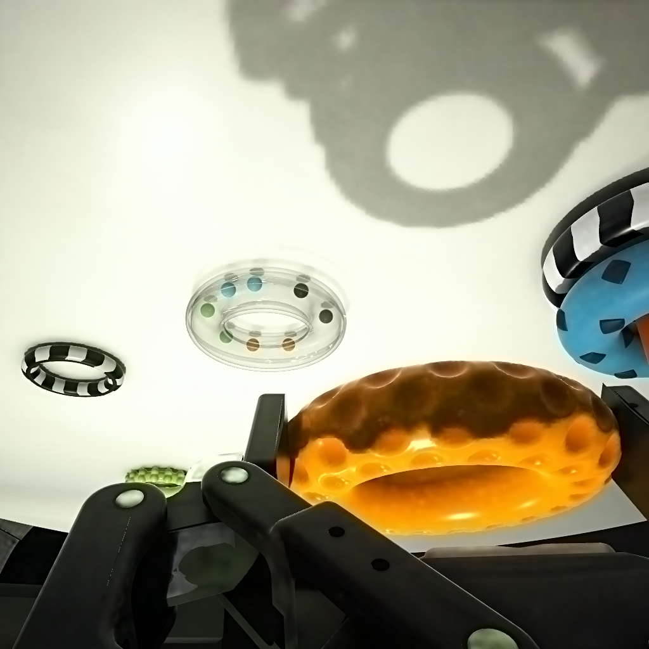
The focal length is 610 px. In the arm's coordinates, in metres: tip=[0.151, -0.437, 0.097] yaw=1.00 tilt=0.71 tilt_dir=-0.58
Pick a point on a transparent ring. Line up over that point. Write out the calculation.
Transparent ring: pixel (206, 314)
Spot straight below the gripper: (403, 131)
Gap right in the image ≈ -0.088 m
Gap up in the image ≈ -0.093 m
Image right, in the arm's axes = (cos(yaw), sin(yaw)) = (cos(1.00), sin(1.00)) = (0.540, 0.841)
Image up, in the arm's axes = (-sin(yaw), cos(yaw)) = (-0.841, 0.540)
Move = gap right · image right + gap up · image up = -0.088 · (0.540, 0.841) + (-0.093) · (-0.841, 0.540) = (0.031, -0.124) m
New position = tip + move = (0.151, -0.437) + (0.031, -0.124) = (0.182, -0.561) m
Distance to move = √(0.031² + (-0.124)²) = 0.128 m
Lined up already (within 0.02 m)? 0.128 ≥ 0.02, so no
